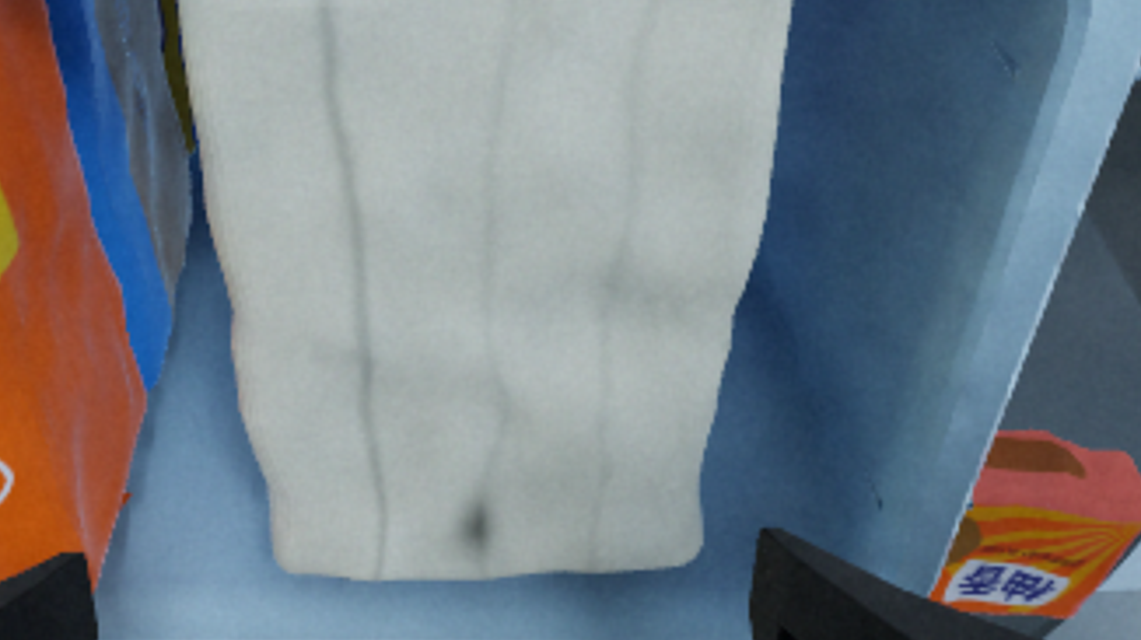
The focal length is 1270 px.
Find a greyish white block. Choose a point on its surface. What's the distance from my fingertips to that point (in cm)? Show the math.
Where the fingertips would meet: at (422, 580), depth ≈ 17.1 cm
Greyish white block: at (572, 204), depth ≈ 19.4 cm
Ahead = object depth − fingertip depth = 19.4 − 17.1 = 2.3 cm
Right of the fingertips ≈ 2.2 cm
Down from the fingertips ≈ -5.5 cm
Straight-line distance = √(ahead² + right² + down²) = √(2.3² + 2.2² + (-5.5)²) = 6.4 cm
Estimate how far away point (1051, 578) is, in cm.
45.9
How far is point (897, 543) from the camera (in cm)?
24.2
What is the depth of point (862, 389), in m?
0.26
